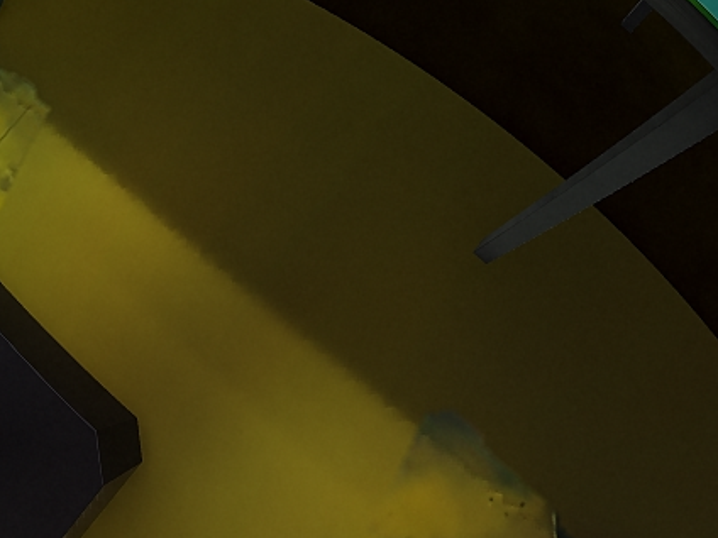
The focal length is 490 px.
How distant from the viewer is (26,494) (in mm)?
587

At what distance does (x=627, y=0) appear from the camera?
4.287 ft

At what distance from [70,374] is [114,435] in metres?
0.149

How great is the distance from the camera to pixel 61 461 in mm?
610

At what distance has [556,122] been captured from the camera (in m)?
1.140

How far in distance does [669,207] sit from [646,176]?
10.7 centimetres

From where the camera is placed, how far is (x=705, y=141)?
1229 mm

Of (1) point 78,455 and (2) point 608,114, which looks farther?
(2) point 608,114

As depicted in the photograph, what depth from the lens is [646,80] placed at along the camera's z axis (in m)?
1.234

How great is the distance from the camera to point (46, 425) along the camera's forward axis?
0.617 meters

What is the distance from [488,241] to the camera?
952 mm

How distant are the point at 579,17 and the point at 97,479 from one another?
1.646m

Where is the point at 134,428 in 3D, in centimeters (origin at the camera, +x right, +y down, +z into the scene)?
(-41.5, 29.8, 80.5)

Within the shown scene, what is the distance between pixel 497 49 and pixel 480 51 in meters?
0.052

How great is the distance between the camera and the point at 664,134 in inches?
17.71

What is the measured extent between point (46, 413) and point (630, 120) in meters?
1.513

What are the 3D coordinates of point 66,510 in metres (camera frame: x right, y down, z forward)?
(-0.447, 0.376, 0.594)

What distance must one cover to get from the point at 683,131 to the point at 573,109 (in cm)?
81.2

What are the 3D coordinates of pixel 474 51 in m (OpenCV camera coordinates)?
(0.309, -0.556, 1.149)
